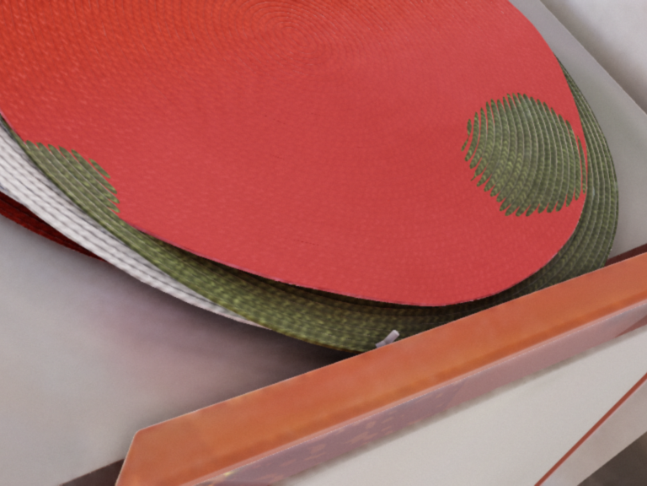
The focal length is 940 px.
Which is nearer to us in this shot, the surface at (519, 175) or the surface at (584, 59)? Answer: surface at (519, 175)
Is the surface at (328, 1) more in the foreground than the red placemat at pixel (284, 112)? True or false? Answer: false
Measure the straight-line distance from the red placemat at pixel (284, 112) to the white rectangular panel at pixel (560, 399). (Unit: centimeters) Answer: 22.2
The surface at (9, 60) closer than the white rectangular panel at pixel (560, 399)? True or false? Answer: true
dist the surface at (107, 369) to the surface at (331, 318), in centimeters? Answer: 10.0
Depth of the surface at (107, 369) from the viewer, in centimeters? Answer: 37.3
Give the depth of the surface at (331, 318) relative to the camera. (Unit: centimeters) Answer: 41.6
